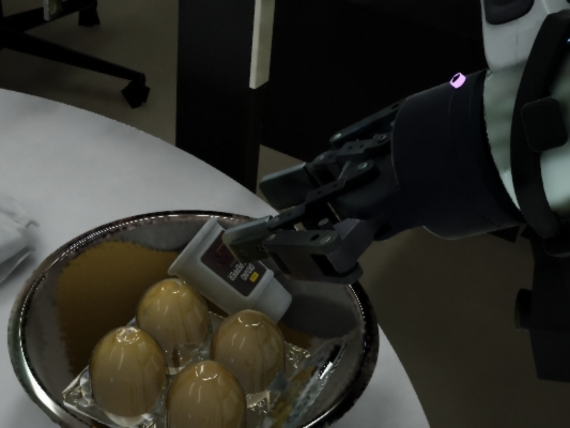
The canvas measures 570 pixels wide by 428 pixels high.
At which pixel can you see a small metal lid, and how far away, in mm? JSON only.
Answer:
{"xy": [291, 391], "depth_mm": 496}

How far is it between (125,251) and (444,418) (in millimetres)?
1078

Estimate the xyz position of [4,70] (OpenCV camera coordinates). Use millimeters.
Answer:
(-703, -361, 2365)

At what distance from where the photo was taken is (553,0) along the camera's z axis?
0.410 meters

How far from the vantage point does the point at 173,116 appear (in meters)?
2.248

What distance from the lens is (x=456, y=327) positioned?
1.729 meters

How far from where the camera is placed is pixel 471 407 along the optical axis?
1.577 meters

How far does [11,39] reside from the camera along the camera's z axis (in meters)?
2.221

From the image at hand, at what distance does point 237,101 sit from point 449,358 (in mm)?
956

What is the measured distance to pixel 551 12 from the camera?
40.1 centimetres

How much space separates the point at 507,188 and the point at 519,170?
14 mm

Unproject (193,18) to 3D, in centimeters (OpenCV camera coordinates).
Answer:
(-8.0, -16.9, 82.1)

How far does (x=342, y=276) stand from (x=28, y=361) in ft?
0.550

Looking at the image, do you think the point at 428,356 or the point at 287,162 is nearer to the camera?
the point at 428,356

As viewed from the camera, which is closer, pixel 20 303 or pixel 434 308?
pixel 20 303

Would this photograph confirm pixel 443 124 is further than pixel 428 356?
No

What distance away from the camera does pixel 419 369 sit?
5.370 ft

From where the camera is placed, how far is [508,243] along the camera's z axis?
1946 millimetres
